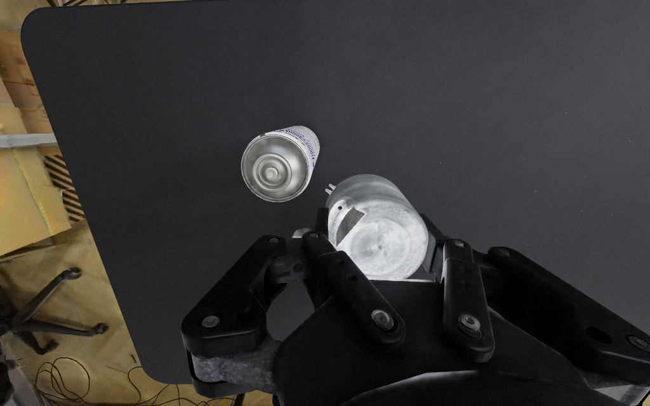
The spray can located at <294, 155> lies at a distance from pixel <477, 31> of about 30.3 cm.
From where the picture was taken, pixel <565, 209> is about 38.6 cm away.
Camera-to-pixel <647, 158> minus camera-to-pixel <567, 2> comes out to 5.8 cm.
